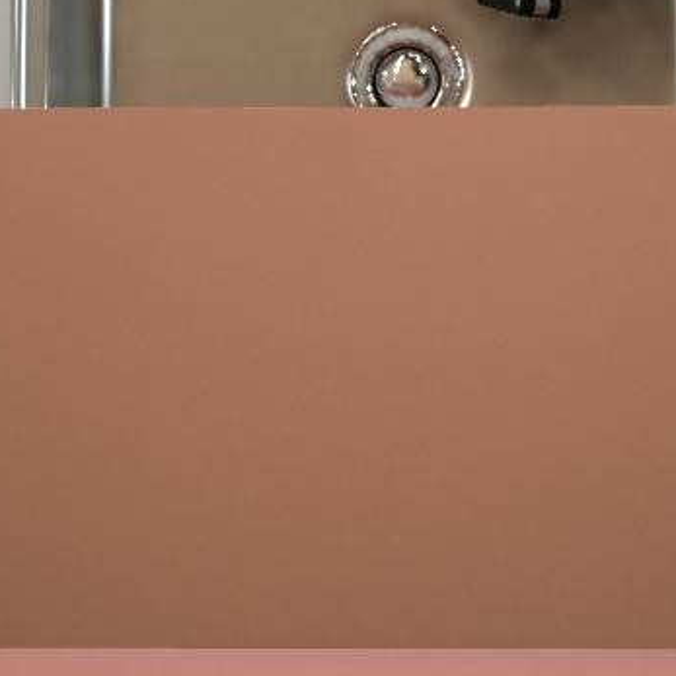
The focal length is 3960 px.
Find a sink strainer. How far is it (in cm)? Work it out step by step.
Pixel: (398, 73)
Edge pixels: (372, 76), (441, 76)
Size in pixels = 441 - 372 = 69 px
Real size ≈ 4.5 cm
Depth = focal length · real size / size in pixels = 3960 · 4.5 / 69 = 258.3 cm
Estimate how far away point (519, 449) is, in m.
1.481
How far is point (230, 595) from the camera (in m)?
1.483
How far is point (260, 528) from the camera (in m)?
1.483
